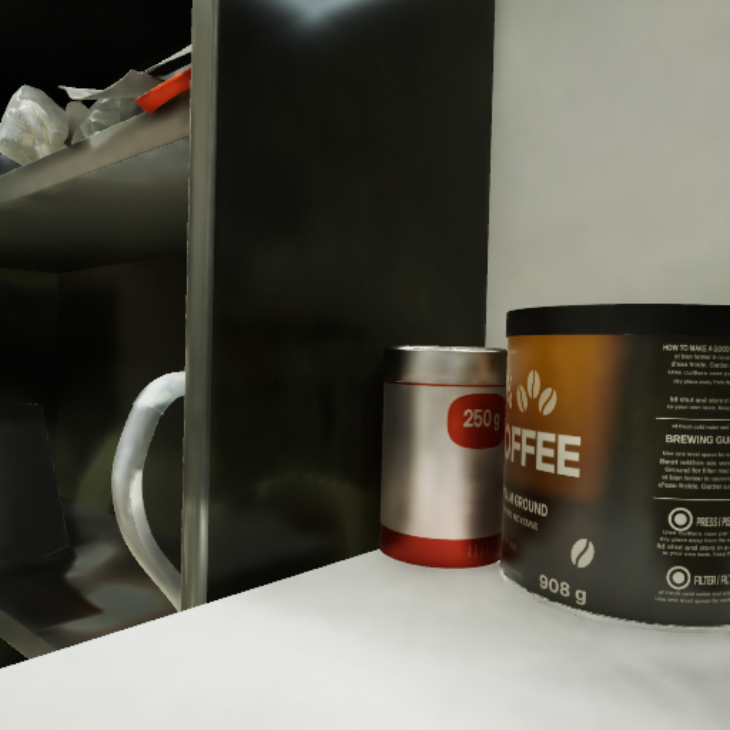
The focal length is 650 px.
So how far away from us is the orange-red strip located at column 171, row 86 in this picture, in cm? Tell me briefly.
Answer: It's about 42 centimeters away.
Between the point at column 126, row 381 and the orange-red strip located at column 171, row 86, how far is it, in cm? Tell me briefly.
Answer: They're about 68 centimeters apart.
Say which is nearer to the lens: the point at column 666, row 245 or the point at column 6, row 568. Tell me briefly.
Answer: It looks like the point at column 666, row 245 is nearer.
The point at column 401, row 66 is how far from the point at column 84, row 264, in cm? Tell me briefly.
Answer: Roughly 72 centimeters.
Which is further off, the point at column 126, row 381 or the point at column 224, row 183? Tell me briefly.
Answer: The more distant is the point at column 126, row 381.
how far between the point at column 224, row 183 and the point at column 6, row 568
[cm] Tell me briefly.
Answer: Somewhere around 64 centimeters.
